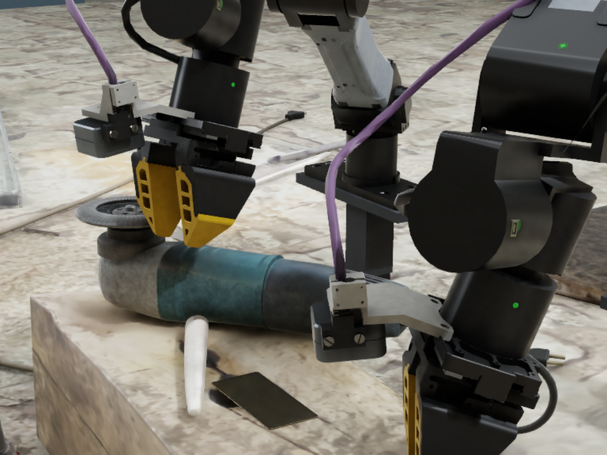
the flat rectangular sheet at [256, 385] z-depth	0.91 metres
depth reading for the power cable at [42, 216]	1.81 metres
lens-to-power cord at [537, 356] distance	1.31 metres
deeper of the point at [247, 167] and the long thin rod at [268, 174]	the long thin rod at [268, 174]
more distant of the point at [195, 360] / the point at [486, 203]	the point at [195, 360]
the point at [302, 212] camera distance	1.85 metres
